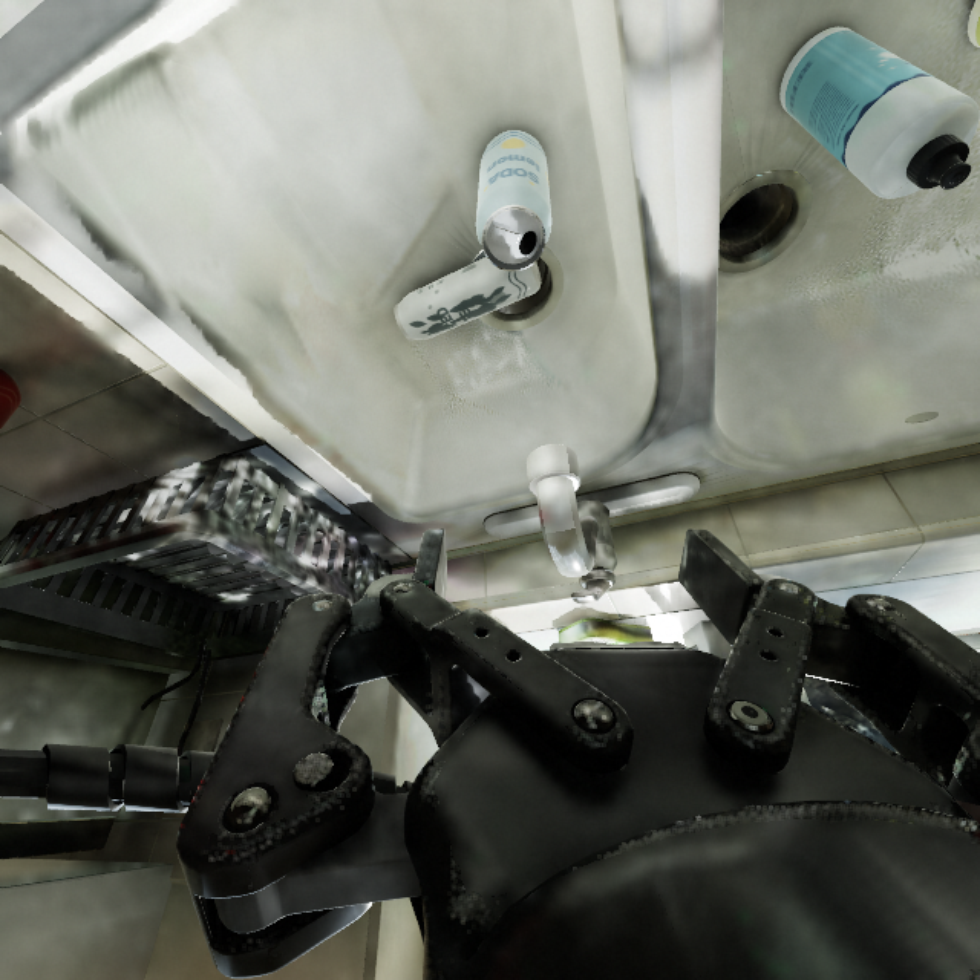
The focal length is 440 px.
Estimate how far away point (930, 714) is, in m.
0.091
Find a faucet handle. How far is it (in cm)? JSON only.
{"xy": [605, 581], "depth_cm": 45.8}
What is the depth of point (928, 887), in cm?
3.1
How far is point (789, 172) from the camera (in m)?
0.468
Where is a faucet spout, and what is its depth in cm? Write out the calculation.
Location: (558, 525)
Opposite edges: (546, 445), (583, 575)
Span in pixels = √((583 − 546)² + (575 − 445)²) = 135 px
Actual span ≈ 8.1 cm
Depth = focal length × actual span ÷ span in pixels = 440 × 8.1 ÷ 135 = 26.4 cm
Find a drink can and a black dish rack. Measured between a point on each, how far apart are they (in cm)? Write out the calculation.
Drink can: pixel (525, 235), depth ≈ 33.8 cm
Black dish rack: pixel (268, 544), depth ≈ 42.5 cm
Offset in the image plane ≈ 34.3 cm
Depth offset = 42.5 − 33.8 = 8.7 cm
Distance = √(offset in the image plane² + depth offset²) = √(34.3² + 8.7²) = 35.4 cm
